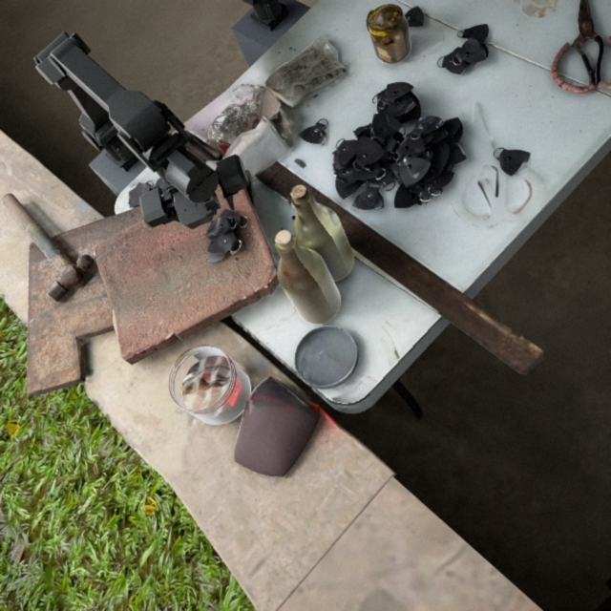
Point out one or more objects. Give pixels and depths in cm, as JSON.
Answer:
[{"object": "corked glass bottle", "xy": [301, 264], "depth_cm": 105.2}, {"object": "dark container", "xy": [271, 410], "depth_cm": 109.4}, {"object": "black leather fob", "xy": [221, 222], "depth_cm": 124.6}, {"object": "dark brown flat strip", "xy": [467, 317], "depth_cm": 111.4}, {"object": "grey round lid", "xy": [327, 370], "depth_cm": 114.5}]

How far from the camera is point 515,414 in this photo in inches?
69.62

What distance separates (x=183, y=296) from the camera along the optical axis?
1.228m

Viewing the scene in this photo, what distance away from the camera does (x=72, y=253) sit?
1.384 m

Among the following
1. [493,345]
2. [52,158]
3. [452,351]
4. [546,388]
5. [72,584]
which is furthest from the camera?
[52,158]

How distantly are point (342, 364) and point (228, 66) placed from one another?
1.803m

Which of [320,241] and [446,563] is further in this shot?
[320,241]

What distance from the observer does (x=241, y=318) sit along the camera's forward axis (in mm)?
1241

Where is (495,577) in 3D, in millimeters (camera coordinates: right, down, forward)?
(260, 371, 936)

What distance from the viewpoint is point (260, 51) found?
1.578m

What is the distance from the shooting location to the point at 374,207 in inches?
49.43

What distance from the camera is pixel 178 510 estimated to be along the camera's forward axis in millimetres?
2093

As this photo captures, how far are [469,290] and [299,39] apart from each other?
0.731 meters

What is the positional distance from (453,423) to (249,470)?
852mm

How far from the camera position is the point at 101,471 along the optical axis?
221.7cm

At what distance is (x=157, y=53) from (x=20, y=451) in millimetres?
1607

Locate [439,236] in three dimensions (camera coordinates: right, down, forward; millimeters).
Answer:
(235, -121, 1200)

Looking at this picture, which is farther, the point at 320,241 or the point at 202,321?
the point at 202,321
